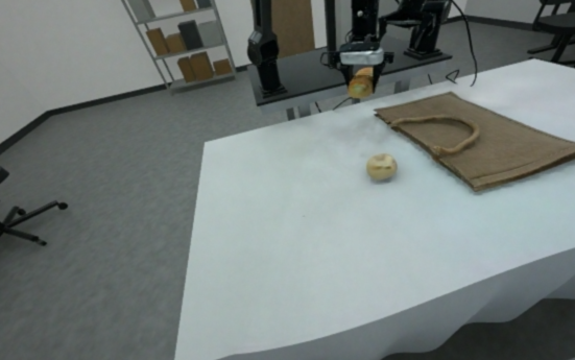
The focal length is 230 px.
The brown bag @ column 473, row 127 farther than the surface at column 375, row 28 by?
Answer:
7.8 cm
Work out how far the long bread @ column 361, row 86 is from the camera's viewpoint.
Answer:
55.4 cm
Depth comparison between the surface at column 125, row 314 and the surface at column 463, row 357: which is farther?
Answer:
the surface at column 125, row 314
